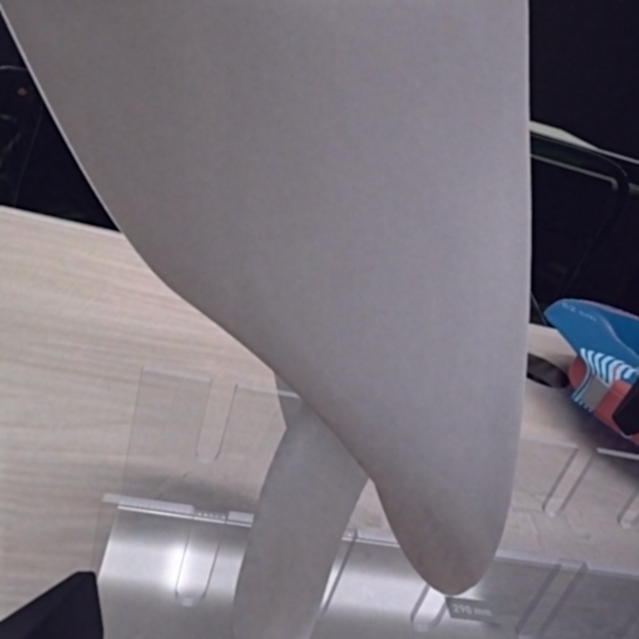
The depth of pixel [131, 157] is 0.082 m.
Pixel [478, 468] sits 0.080 m from the camera.
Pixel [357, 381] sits 0.077 m from the camera.
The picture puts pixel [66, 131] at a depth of 0.087 m.
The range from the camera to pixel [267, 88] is 0.070 m.
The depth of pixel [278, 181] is 0.073 m.
